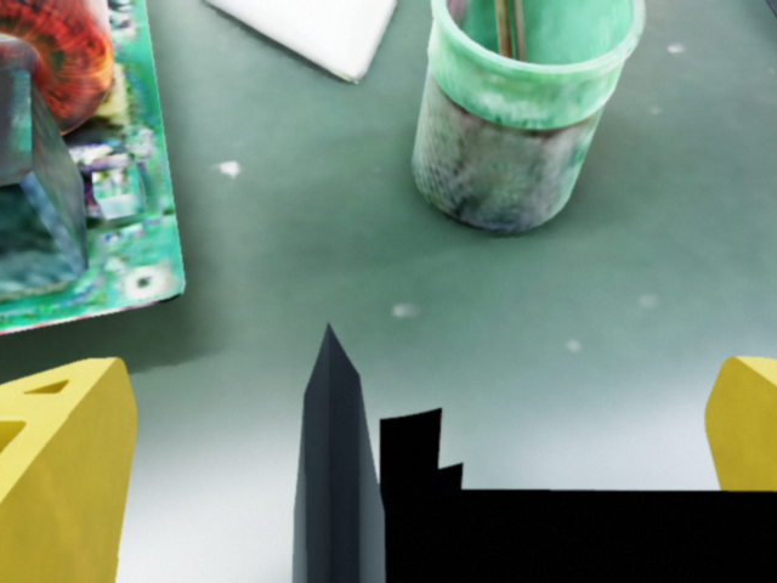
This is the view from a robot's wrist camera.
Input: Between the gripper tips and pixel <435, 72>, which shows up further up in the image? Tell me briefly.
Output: Pixel <435, 72> is further up in the image.
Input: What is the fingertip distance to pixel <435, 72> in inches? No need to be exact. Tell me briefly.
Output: Looks like 5 in.
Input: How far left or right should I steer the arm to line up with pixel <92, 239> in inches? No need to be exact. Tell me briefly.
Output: About 3 in to the left.
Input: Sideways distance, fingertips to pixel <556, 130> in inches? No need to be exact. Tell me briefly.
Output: About 2 in to the right, I think.
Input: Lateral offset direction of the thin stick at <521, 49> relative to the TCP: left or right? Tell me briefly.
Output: Right!
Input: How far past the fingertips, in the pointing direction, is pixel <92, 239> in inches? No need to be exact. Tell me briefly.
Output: Around 3 in to go.
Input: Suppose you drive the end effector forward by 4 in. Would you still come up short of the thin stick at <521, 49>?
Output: Yes
